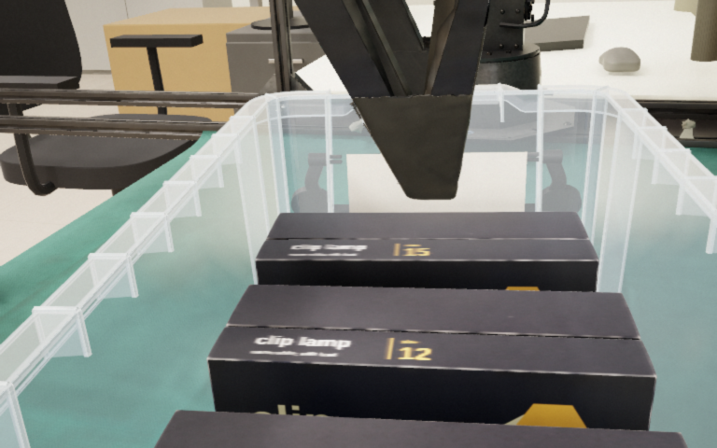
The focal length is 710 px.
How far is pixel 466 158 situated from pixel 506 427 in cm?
19.5

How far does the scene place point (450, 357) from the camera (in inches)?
8.91

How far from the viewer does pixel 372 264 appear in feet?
0.968

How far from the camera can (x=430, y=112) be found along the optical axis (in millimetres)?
159

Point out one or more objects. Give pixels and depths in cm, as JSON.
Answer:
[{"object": "small grey rounded block", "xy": [621, 61], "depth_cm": 118.4}]

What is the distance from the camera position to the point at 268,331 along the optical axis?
0.808 feet

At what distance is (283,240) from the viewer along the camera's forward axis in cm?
31.6

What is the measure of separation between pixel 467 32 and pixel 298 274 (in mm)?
174

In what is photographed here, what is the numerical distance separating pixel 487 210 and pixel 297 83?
662 mm

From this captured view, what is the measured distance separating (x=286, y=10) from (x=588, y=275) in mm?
765

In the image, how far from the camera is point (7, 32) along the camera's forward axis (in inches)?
70.77

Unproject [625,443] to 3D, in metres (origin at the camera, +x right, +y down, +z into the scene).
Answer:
(0.070, 0.058, 0.186)

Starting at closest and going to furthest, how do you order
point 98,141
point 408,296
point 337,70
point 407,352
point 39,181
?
point 337,70 < point 407,352 < point 408,296 < point 39,181 < point 98,141

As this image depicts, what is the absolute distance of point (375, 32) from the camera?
154 millimetres

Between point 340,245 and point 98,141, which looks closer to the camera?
point 340,245

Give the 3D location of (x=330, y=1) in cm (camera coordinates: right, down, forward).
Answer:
(-0.6, -4.5, 14.3)

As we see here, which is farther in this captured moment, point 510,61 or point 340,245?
point 510,61

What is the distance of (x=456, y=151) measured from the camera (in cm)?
16.6
